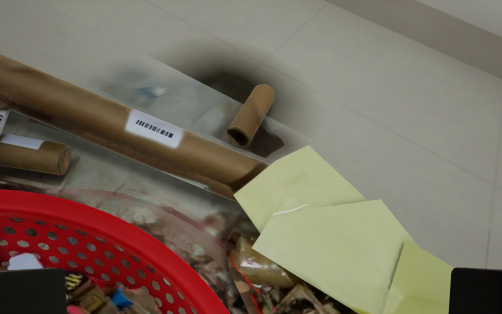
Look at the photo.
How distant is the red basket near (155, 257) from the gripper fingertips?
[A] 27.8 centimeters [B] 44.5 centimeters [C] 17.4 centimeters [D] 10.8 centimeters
[A]
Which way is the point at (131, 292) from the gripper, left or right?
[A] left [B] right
[A]
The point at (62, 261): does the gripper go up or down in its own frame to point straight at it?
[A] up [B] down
[B]
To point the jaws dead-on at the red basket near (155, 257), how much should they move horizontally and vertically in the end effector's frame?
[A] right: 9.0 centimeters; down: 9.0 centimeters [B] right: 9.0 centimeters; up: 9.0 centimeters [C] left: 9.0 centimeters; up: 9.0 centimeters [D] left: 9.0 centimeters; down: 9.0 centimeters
[D]
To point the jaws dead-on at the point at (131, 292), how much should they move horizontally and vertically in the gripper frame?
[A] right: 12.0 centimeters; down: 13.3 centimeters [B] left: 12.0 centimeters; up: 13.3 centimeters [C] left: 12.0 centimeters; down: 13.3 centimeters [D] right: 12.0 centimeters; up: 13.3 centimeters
[C]
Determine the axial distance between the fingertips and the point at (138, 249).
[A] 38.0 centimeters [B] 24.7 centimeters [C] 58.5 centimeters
[B]
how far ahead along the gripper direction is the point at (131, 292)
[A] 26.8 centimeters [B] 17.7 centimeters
[A]
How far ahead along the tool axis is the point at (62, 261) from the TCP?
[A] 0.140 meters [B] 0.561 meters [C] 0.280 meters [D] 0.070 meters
[C]
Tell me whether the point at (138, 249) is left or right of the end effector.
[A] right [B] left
[B]
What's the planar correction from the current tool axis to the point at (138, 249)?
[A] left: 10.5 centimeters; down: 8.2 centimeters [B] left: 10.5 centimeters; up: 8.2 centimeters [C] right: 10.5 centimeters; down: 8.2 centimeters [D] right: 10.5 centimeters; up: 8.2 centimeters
[A]
